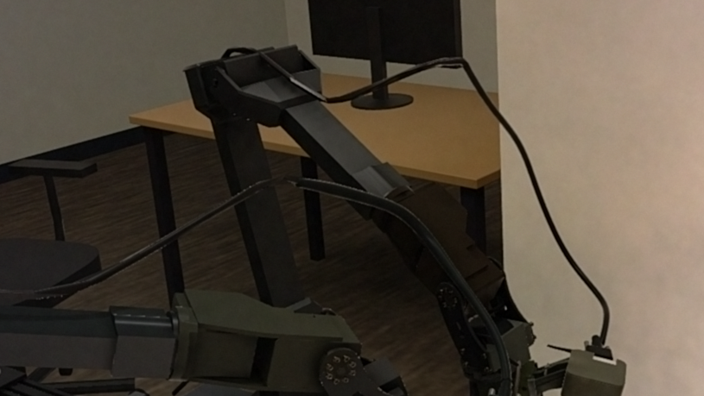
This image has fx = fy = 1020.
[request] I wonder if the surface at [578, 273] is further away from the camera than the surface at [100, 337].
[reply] Yes
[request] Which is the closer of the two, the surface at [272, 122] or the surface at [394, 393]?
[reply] The nearer one is the surface at [394, 393].
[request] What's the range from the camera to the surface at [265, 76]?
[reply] Maybe 963 mm.
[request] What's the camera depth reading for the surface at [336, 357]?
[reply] The surface at [336, 357] sits about 640 mm away.
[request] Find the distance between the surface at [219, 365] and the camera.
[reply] Approximately 634 mm.
